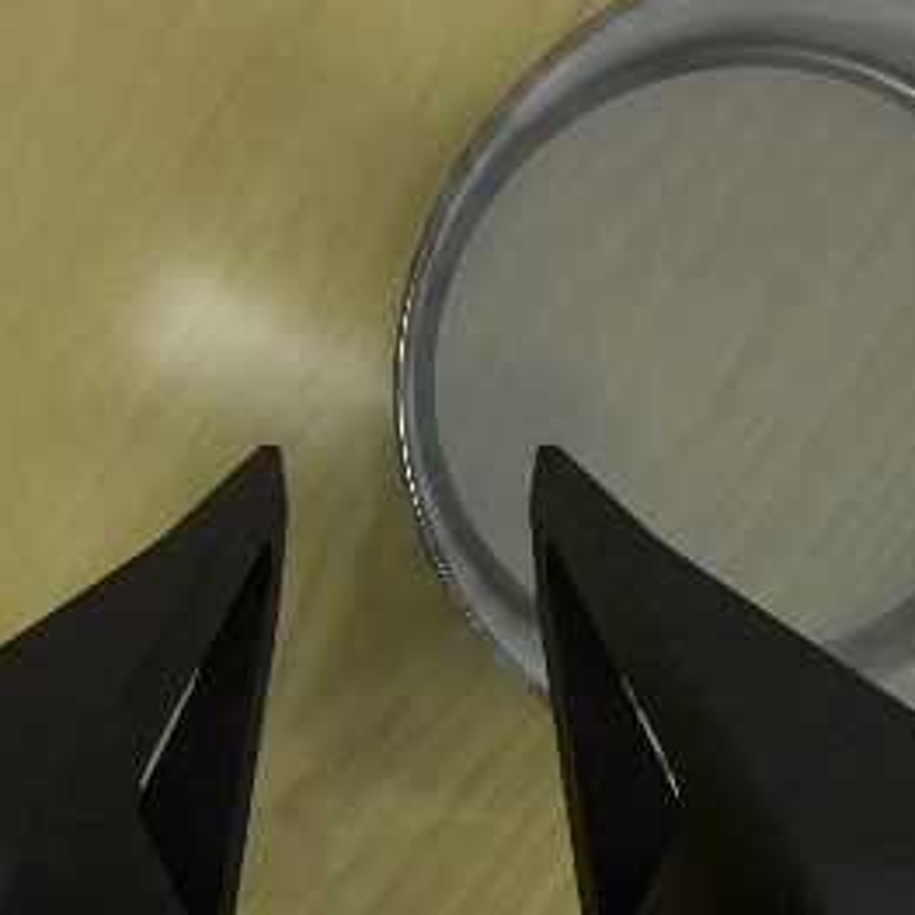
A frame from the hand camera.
Given the gripper's current pointing direction, how far ahead of the fingertips is the point at (516, 582) in mm? Answer: Approx. 23 millimetres
Relative to the hand, does the point at (516, 582) fall on the left or right? Answer: Right
